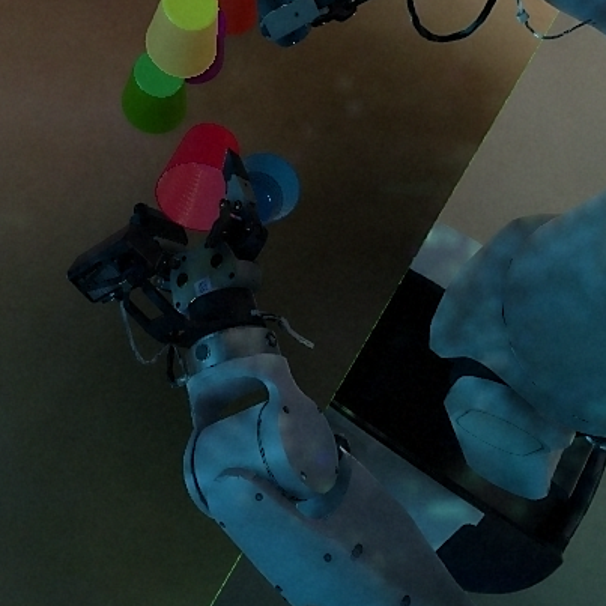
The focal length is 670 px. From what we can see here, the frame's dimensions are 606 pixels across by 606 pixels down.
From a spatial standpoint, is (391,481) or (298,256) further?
(391,481)

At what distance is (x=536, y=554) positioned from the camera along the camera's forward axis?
1274mm

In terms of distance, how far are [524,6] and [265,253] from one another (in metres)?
0.524

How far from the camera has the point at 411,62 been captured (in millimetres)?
883

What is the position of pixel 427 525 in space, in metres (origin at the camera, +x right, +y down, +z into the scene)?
(0.219, 0.396, 1.221)

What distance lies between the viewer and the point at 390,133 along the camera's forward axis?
862mm

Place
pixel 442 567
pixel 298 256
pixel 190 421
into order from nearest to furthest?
pixel 442 567 → pixel 190 421 → pixel 298 256

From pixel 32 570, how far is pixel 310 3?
2.019ft

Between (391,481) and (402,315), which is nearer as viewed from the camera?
(391,481)

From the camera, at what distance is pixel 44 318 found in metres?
0.717

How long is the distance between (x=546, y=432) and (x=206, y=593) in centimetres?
40.7

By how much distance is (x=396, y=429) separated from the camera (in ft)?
4.738

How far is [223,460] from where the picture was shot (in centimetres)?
48.2

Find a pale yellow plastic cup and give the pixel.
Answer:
(175, 23)

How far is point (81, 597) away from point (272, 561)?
33.6 cm

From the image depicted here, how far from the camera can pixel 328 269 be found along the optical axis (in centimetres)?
81.7

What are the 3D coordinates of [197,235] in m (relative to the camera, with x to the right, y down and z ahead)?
(-0.125, -0.080, 0.776)

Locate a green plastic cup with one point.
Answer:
(158, 112)

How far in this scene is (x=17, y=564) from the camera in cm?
68.4
